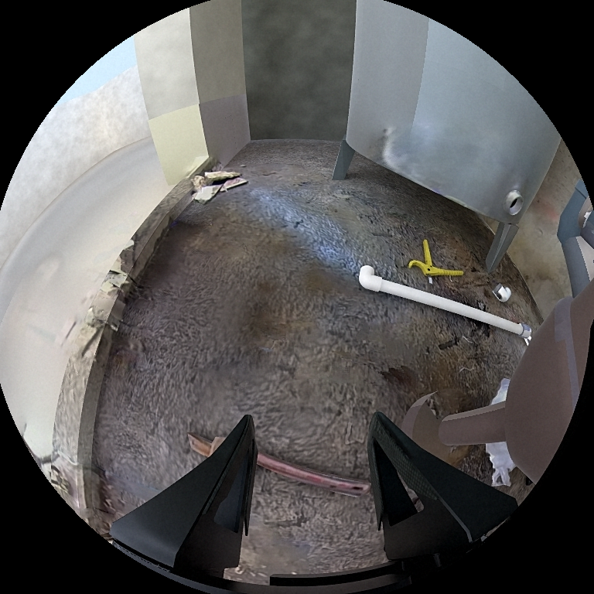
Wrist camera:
farther target (the reddish bar at <308, 473>, the yellow pipe cutter at <426, 269>) ... The yellow pipe cutter.
camera depth of the white pvc pipe at <487, 318> ... 41.9 cm.
sensor-to-pixel <332, 100> distance ... 102.5 cm.
pixel <495, 204> distance from viewpoint ... 37.3 cm.
depth to pixel <242, 499> ... 6.1 cm.
3D distance between the white pvc pipe at <487, 318> and the yellow pipe cutter at <426, 269> ... 23.5 cm.
